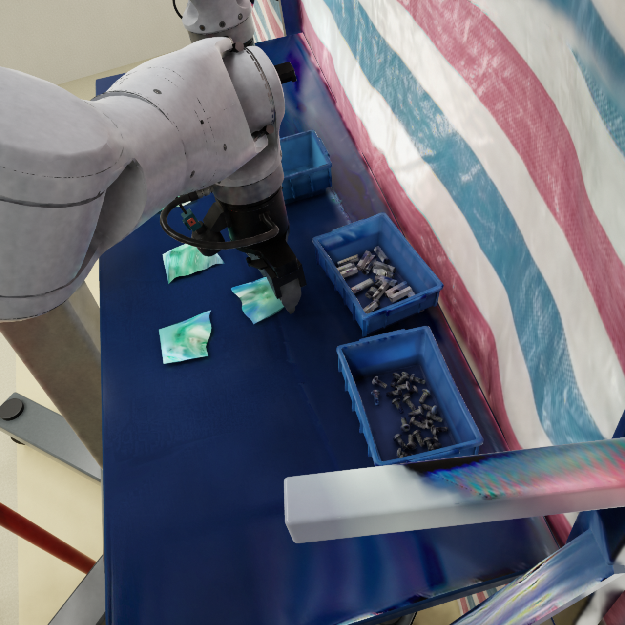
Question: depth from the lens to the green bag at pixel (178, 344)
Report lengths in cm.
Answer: The picture puts the green bag at pixel (178, 344) at a depth of 77.7cm.

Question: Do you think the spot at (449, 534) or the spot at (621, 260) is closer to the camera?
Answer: Of the spot at (621, 260) and the spot at (449, 534), the one nearer the lens is the spot at (621, 260).

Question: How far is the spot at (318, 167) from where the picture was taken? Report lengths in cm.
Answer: The depth of the spot at (318, 167) is 90.5cm.

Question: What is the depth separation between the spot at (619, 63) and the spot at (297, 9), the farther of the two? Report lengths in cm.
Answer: The spot at (297, 9) is farther from the camera than the spot at (619, 63) by 92.5cm.

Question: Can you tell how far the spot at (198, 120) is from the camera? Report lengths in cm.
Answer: The spot at (198, 120) lies at roughly 48.2cm from the camera.

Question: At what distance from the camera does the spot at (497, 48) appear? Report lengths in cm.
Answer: The picture puts the spot at (497, 48) at a depth of 60.2cm.

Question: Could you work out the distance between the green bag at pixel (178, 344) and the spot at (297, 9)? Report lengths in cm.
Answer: The straight-line distance between the green bag at pixel (178, 344) and the spot at (297, 9) is 81.7cm.

